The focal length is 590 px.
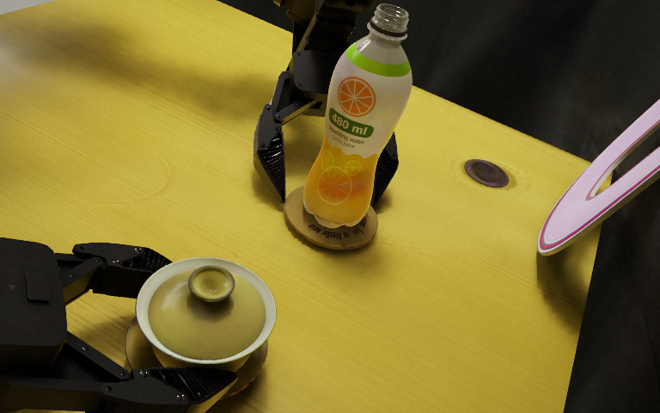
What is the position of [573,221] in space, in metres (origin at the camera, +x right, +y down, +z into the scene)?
(0.226, 0.014, 0.547)

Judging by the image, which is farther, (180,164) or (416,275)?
(180,164)

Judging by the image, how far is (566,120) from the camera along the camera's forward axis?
0.94 meters

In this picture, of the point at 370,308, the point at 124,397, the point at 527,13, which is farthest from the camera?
the point at 527,13

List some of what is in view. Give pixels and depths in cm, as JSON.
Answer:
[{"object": "teacup lid", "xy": [210, 314], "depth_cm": 37.6}, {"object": "water bottle", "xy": [361, 139], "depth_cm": 49.4}]

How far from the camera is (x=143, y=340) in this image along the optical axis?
413 millimetres

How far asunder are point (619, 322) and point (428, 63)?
0.68m

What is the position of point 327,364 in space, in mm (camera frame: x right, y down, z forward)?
(-2, 121, 452)

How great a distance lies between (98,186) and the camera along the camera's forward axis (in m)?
0.55

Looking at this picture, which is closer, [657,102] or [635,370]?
[635,370]

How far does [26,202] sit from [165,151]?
148 mm

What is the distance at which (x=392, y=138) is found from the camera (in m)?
0.62

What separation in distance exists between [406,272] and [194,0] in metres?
0.62

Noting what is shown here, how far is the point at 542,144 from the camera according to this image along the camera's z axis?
0.82 m

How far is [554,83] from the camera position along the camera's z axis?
0.96 m

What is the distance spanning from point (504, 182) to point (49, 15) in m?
0.64

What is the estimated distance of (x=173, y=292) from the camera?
15.22 inches

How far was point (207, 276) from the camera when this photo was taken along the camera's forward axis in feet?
1.27
